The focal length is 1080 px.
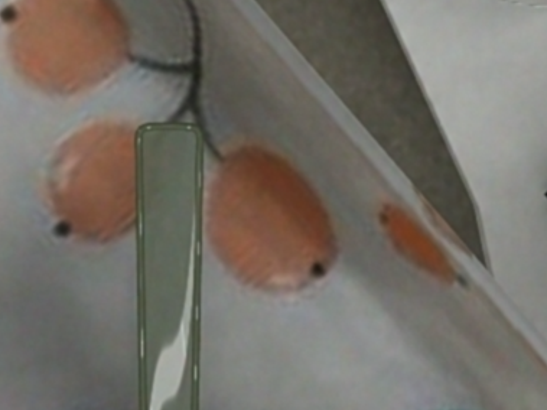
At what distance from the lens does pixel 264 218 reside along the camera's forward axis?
197 millimetres

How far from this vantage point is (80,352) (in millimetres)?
197

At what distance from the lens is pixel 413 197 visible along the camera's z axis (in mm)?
219

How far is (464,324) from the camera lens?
0.701 feet

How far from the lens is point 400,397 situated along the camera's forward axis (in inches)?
8.00

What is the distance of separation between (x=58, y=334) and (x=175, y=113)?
0.046 meters

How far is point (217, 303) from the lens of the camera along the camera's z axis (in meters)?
0.198

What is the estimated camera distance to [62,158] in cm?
19.2

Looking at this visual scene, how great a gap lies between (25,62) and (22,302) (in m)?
0.044

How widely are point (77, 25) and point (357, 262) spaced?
0.067 meters

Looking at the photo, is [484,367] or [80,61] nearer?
[80,61]

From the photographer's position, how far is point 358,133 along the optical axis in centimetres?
21.6

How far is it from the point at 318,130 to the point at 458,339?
0.159 feet

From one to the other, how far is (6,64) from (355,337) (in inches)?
3.17

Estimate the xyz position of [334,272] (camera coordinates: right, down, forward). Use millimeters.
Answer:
(11, 12, 200)

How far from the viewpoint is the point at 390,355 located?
7.98 inches

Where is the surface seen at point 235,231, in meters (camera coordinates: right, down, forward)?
(-0.007, 0.005, 0.196)

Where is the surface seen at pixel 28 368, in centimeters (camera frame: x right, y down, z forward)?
(-4.5, 3.0, 19.6)

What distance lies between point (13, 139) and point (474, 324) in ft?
0.314
